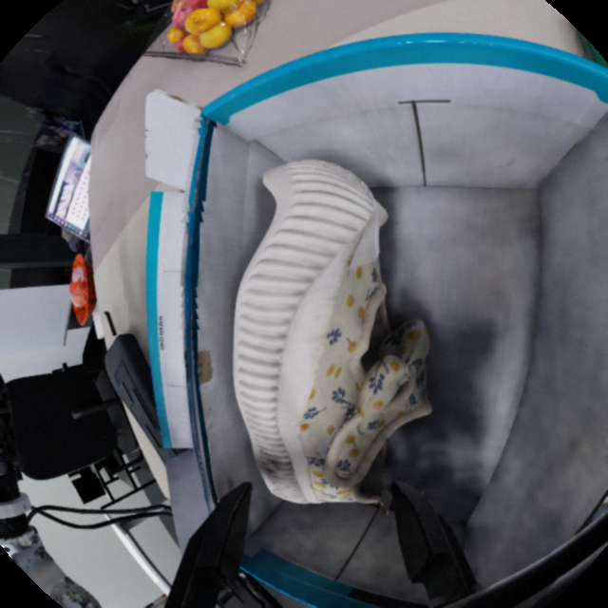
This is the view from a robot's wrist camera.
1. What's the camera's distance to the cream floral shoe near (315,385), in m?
About 0.082 m from the camera.
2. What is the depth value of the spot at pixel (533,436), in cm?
About 8.0 cm from the camera.
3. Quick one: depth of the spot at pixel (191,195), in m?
0.081 m from the camera.
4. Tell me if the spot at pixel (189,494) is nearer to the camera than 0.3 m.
yes
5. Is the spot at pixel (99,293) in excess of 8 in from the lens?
yes
